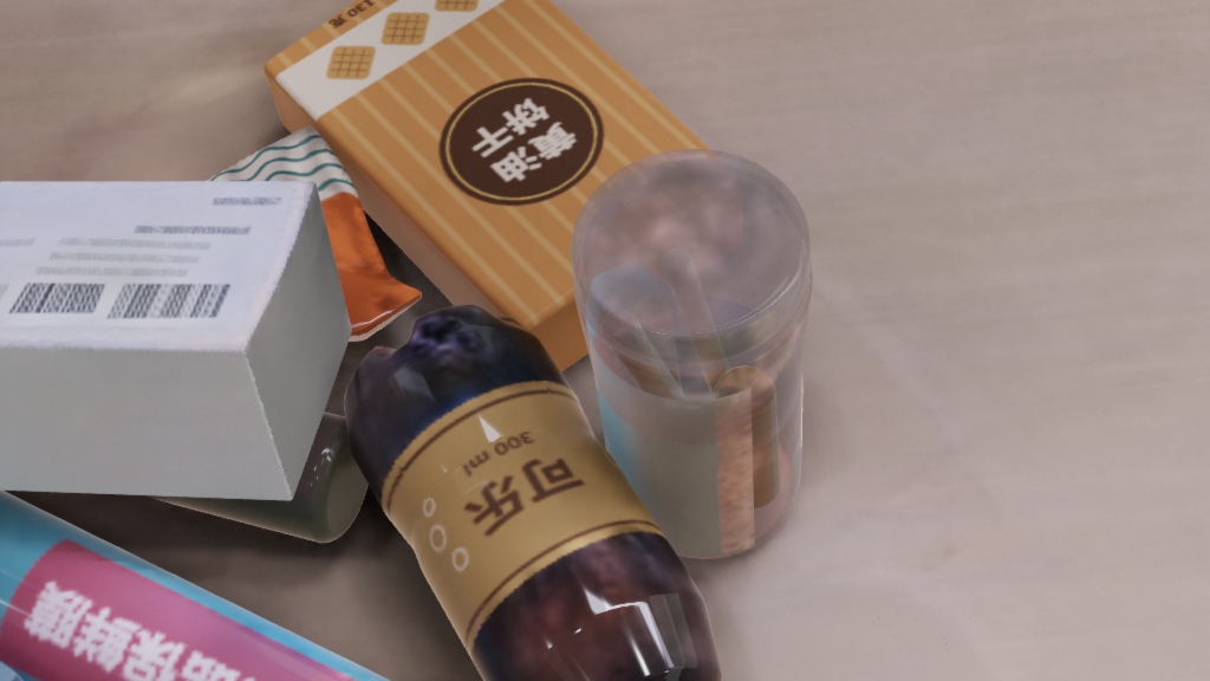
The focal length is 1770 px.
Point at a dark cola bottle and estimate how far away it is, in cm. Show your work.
Position in the image: (514, 488)
Edges: (427, 582), (620, 468)
Apparent size = √((620 − 427)² + (582 − 468)²) = 224 px
Physical size ≈ 5.7 cm
Depth = focal length × physical size / apparent size = 1770 × 5.7 / 224 = 45.0 cm
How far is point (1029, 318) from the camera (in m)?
0.52
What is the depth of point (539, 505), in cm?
43.3
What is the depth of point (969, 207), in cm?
54.4
